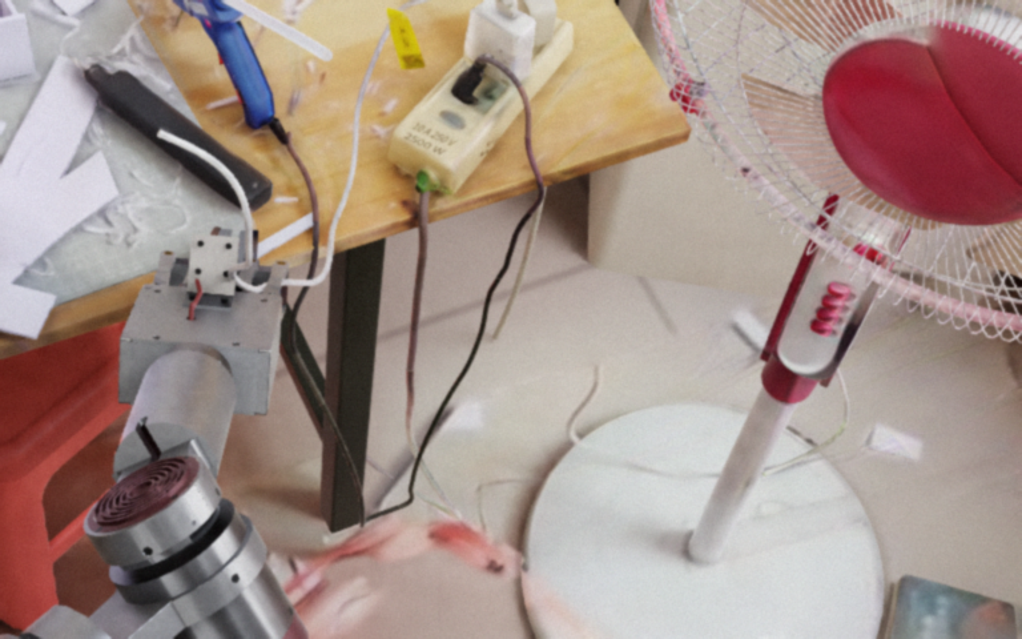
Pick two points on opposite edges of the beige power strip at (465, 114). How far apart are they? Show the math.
True size ~ 9.3 cm
Opposite edges: (412, 175), (496, 80)
Apparent size = sqrt((496 - 412)**2 + (175 - 80)**2) = 127 px
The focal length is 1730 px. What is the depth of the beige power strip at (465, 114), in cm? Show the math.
Depth = focal length * true size / apparent size = 1730 * 9.3 / 127 = 126.7 cm
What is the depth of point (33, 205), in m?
1.15
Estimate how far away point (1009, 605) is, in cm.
186.0
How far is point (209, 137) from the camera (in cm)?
117.6
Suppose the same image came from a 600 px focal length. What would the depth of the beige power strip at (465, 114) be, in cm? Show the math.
Depth = focal length * true size / apparent size = 600 * 9.3 / 127 = 43.9 cm
